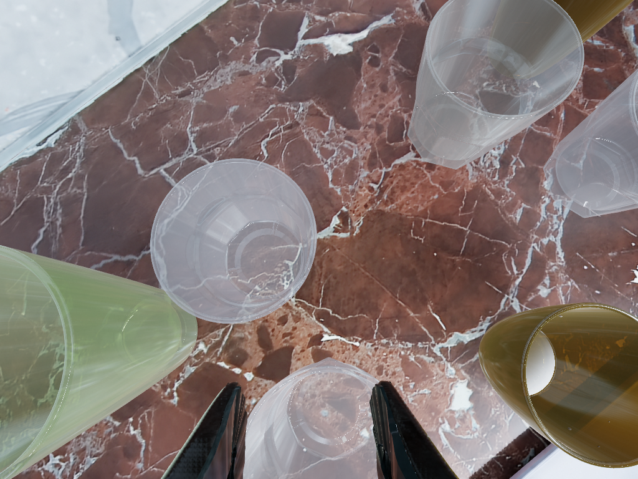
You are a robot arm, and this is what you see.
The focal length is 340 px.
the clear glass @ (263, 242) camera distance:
25.0 cm
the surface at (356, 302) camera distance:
24.8 cm
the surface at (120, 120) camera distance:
28.2 cm
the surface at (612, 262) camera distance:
24.7 cm
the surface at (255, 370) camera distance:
24.2 cm
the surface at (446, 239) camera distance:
25.4 cm
